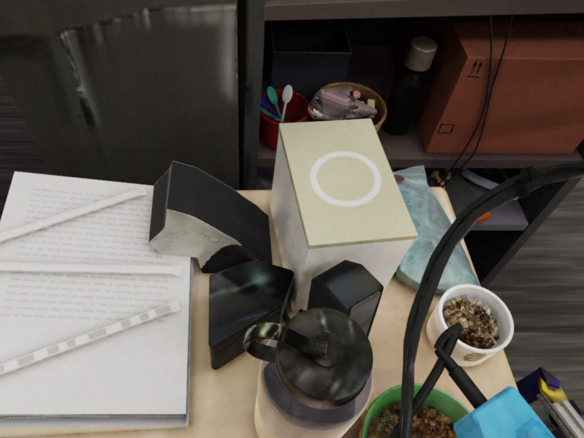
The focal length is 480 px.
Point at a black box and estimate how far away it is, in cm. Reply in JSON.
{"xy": [239, 306], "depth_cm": 51.3}
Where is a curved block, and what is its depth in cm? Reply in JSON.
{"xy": [233, 231], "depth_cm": 55.6}
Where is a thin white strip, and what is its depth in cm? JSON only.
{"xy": [6, 234], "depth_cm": 53.0}
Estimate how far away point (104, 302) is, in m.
0.522
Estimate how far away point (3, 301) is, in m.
0.497
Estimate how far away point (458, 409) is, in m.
0.472
